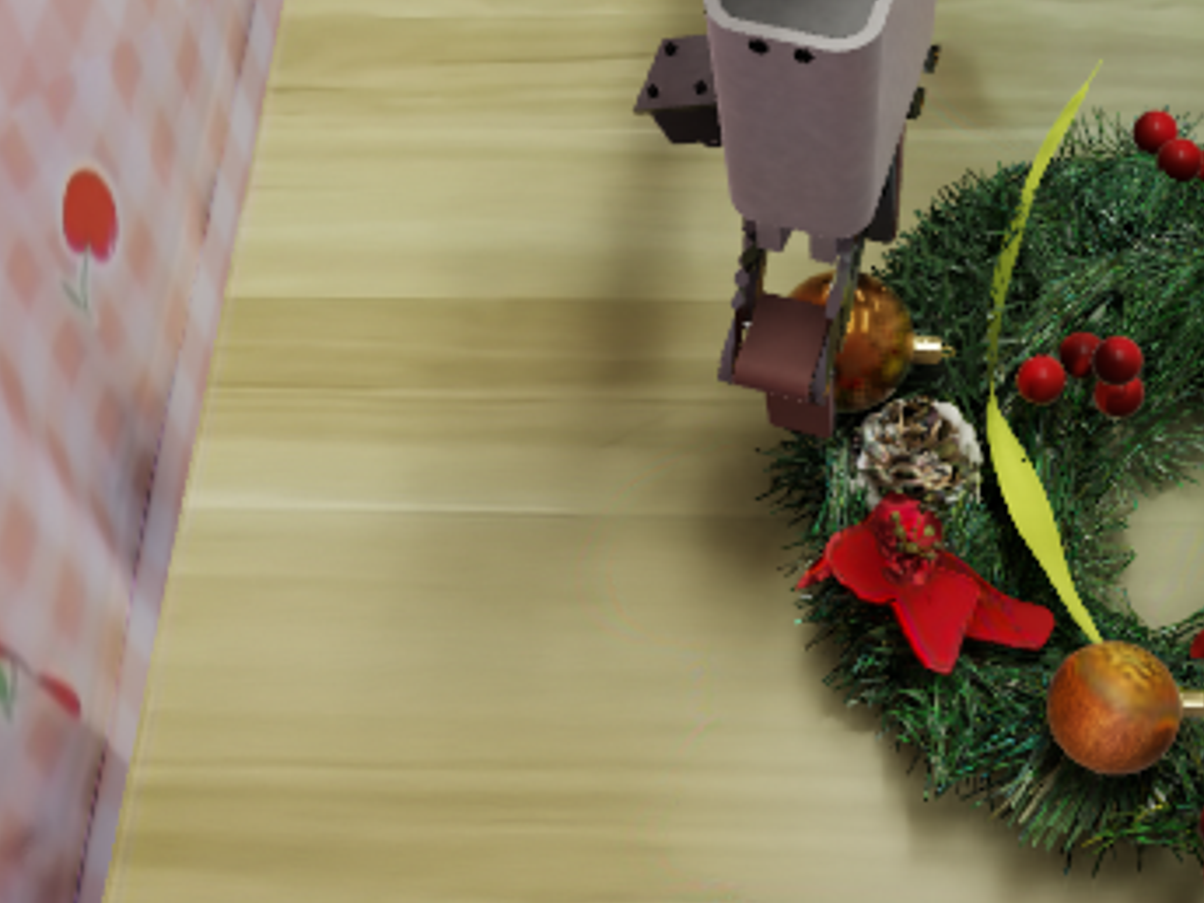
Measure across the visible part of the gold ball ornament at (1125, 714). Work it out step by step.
True span ≈ 3.7 cm
Opposite edges: (1058, 668), (1168, 745)
Span in pixels = √((1168 - 1058)² + (745 - 668)²) = 134 px
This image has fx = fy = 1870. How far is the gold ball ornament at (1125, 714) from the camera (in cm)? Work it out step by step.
Depth = focal length × true span / span in pixels = 1870 × 3.7 / 134 = 51.6 cm
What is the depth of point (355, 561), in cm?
68.3
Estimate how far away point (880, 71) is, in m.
0.449
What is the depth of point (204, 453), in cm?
70.9
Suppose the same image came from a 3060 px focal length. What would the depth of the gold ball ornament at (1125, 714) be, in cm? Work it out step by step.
Depth = focal length × true span / span in pixels = 3060 × 3.7 / 134 = 84.5 cm
